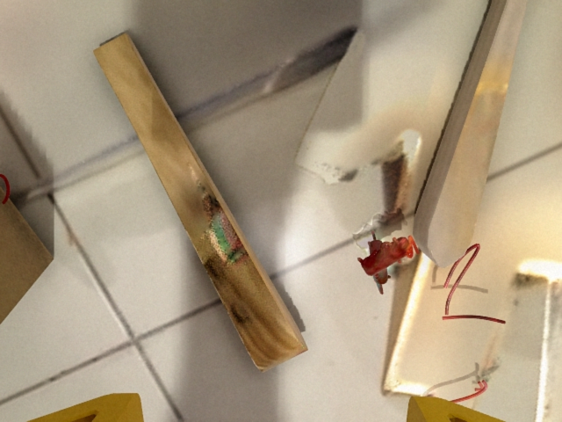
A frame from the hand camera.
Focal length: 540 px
The surface at (464, 93) from the surface at (474, 214), distance? Tell me briefly.
Straight line: 6 centimeters.
How far are the surface at (288, 338) and the surface at (208, 229) from each other? Tell me briefly.
Roughly 7 centimeters in a straight line.
Less than 50 centimeters between the lens and the surface at (208, 229)?
yes
In this photo, does the surface at (31, 258) lie less than 49 centimeters from the point the shot was taken from?
yes
distance from camera to the surface at (166, 112)? Tell me briefly.
Around 26 centimeters.
Camera-to-surface at (494, 69) range? Tell me briefly.
Approximately 26 centimeters.
distance camera the surface at (288, 338)
Tell me briefly.
Approximately 28 centimeters.
